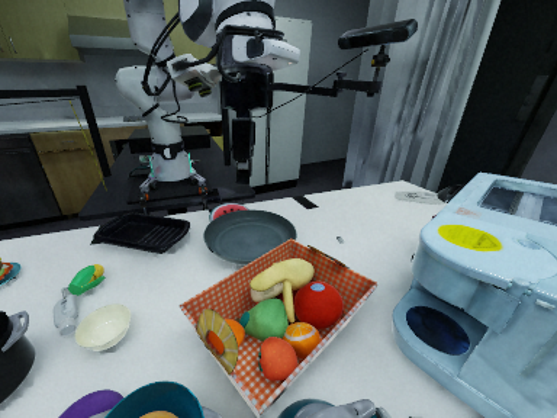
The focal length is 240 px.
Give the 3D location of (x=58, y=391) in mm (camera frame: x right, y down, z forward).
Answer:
(-317, 262, 308)

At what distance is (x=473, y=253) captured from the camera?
31.8 cm

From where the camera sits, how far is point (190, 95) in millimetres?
819

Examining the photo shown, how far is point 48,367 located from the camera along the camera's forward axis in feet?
1.09

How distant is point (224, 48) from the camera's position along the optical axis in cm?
33.8

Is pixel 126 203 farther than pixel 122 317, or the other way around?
pixel 126 203

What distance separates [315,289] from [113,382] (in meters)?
0.34

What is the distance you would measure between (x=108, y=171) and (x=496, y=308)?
126.4 centimetres

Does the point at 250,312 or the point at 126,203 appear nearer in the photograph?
the point at 250,312

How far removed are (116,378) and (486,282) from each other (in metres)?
0.50

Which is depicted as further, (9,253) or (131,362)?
(9,253)

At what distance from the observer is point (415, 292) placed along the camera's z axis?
0.48 m

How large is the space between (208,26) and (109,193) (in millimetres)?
763

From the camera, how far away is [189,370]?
0.35m

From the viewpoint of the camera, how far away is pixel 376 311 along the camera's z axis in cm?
48.7

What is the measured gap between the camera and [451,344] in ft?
1.28

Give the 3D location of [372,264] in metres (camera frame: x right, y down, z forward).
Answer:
(0.219, 0.136, 0.612)
